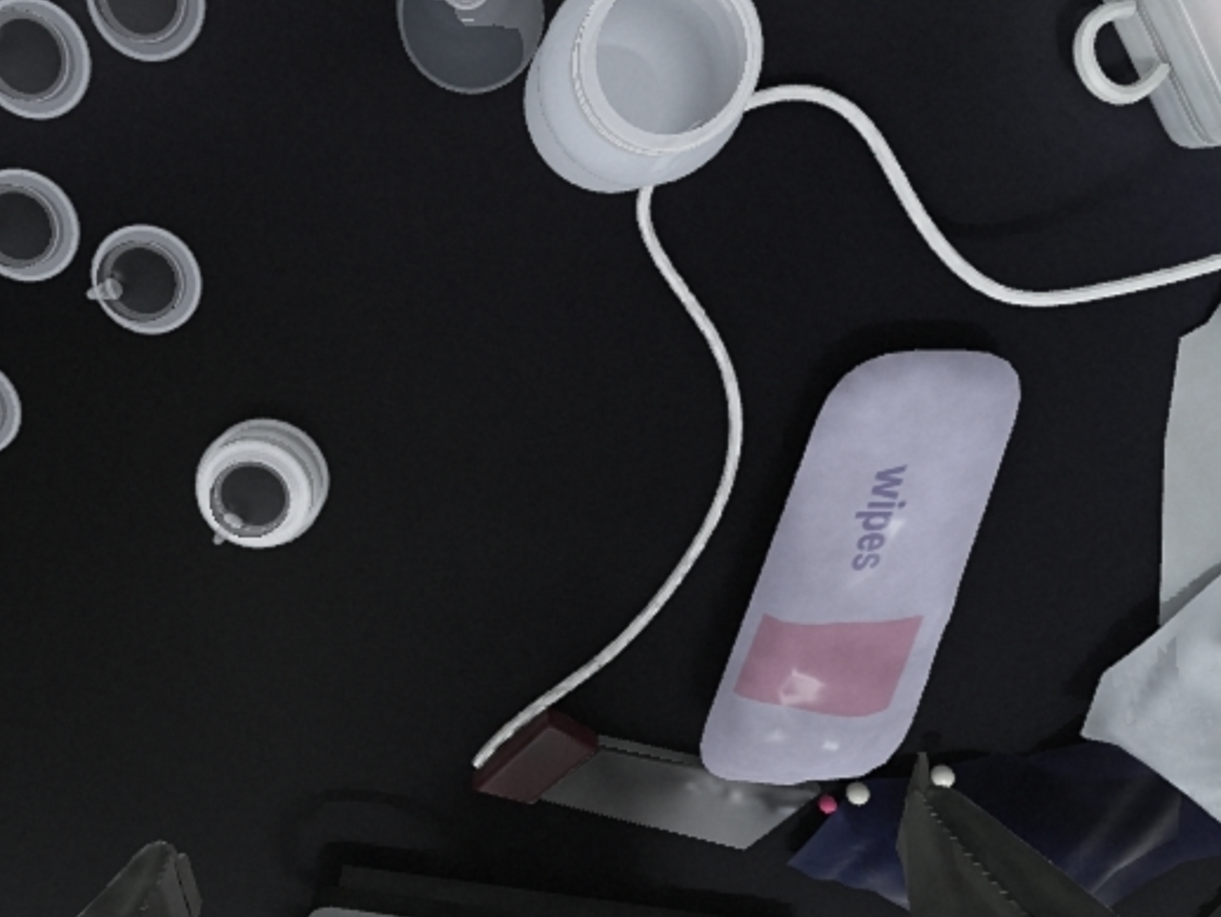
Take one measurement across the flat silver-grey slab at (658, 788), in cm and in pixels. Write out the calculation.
Real size ≈ 8.7 cm
Edge pixels: (573, 770), (787, 817)
Size in the image = √((787 - 573)² + (817 - 770)²) = 219 px
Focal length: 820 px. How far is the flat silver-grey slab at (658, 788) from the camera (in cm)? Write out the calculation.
Depth = focal length · real size / size in the image = 820 · 8.7 / 219 = 32.6 cm
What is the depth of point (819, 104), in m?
0.263
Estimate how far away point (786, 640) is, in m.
0.275
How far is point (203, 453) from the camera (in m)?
0.293
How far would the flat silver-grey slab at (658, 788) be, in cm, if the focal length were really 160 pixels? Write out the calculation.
Depth = focal length · real size / size in the image = 160 · 8.7 / 219 = 6.4 cm
